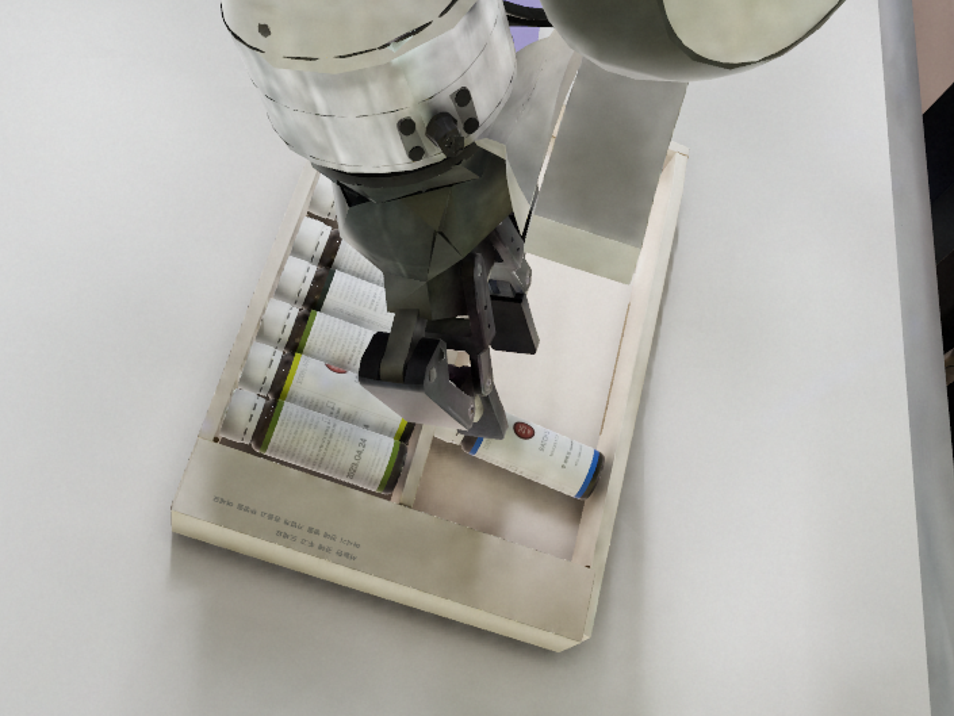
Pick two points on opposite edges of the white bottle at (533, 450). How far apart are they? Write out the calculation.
True size ≈ 2.4 cm
Edge pixels: (523, 476), (543, 427)
Size in pixels = sqrt((543 - 523)^2 + (476 - 427)^2) = 53 px
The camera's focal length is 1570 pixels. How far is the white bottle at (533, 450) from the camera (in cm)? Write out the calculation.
Distance from the camera = focal length * true size / size in pixels = 1570 * 2.4 / 53 = 71.1 cm
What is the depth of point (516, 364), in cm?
75.5
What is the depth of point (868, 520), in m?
0.80
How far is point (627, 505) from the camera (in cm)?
74.4
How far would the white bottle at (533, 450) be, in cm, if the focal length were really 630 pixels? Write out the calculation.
Distance from the camera = focal length * true size / size in pixels = 630 * 2.4 / 53 = 28.5 cm
